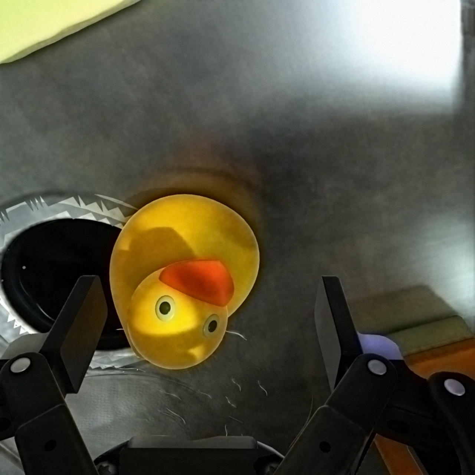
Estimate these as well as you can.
Operator: fingertips—point (230,39) distance? In meters, please. Roughly is fine.
Robot: 0.09 m
Operator: gap between jaw tips and point (260,218)? In meters, please. Roughly is fine.
Robot: 0.03 m
Operator: Left or right: which way must the jaws travel to line up with point (155,410)?
Robot: left
